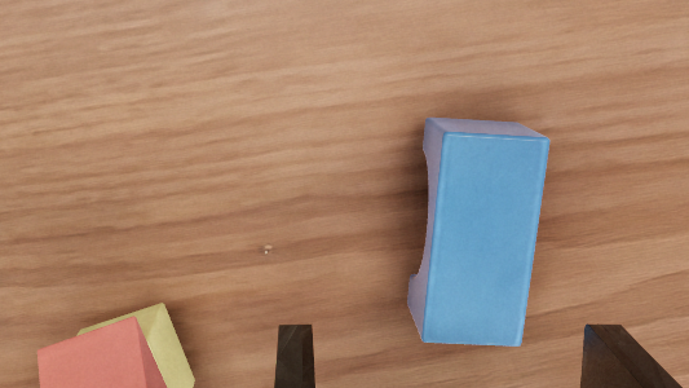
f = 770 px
Order the blue arch @ 451,307 and the spot at pixel 297,338 by distance to the camera: which is closest?
=> spot at pixel 297,338
Is the spot at pixel 681,282 at a shallower depth than the spot at pixel 526,264? Answer yes or no.
=> No
What distance is the spot at pixel 193,320 from the camera at? Give it in meters. Round it.
=> 0.24
